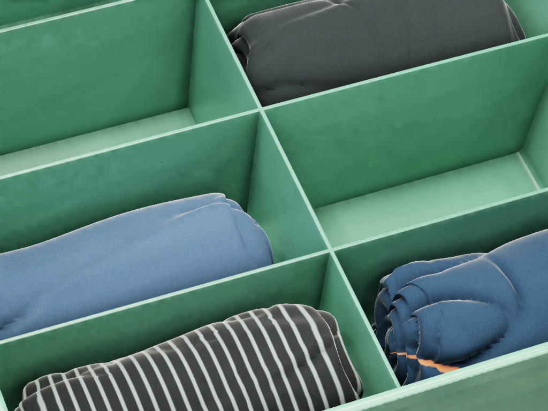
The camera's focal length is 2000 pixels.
> Guess how far pixel (x=38, y=113) is from the lens. Tell me briefly.
Its depth is about 27.9 inches.
> Is distance camera to pixel (x=22, y=319) smaller than 10 inches?
No
> I'd like the distance from the camera to pixel (x=528, y=227). Tell me briefly.
That's 26.0 inches.
> How far back from the lens is pixel (x=157, y=275)? Tell me briefly.
Pixel (x=157, y=275) sits about 24.9 inches away.
